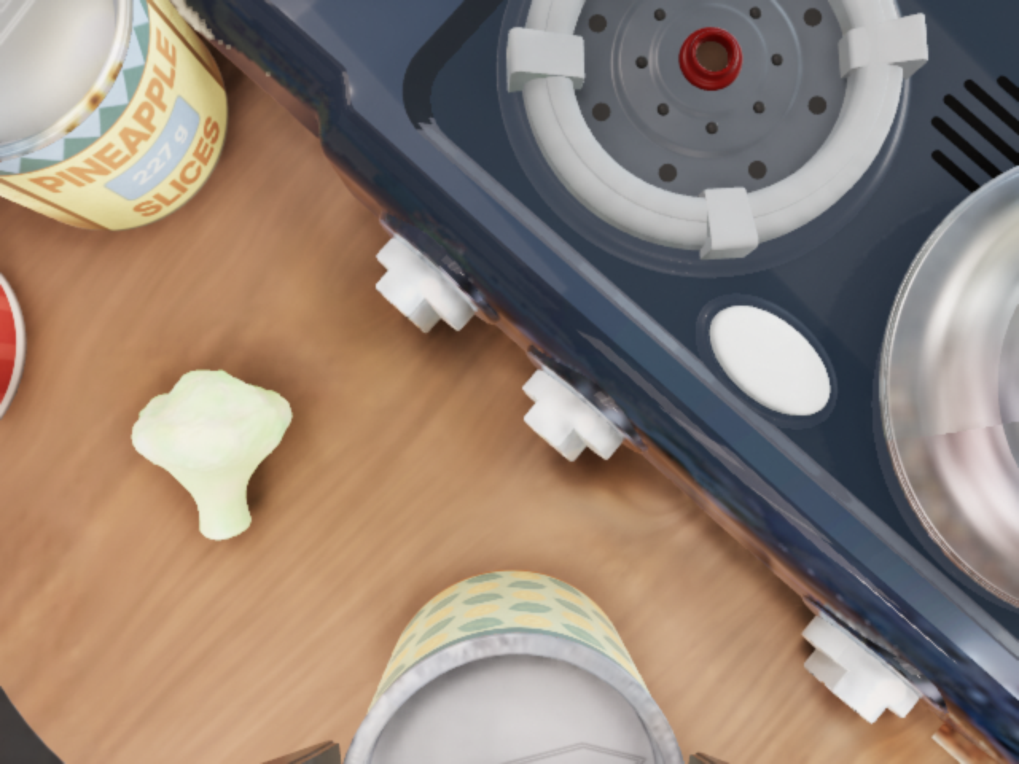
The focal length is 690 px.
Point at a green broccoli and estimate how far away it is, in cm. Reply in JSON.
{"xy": [222, 417], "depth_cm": 15.8}
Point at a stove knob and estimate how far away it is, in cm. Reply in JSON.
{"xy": [556, 414], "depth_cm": 15.8}
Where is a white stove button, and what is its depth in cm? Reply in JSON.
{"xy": [744, 355], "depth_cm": 14.4}
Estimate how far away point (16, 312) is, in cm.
18.3
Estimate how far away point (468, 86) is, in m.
0.150
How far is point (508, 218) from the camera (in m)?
0.146
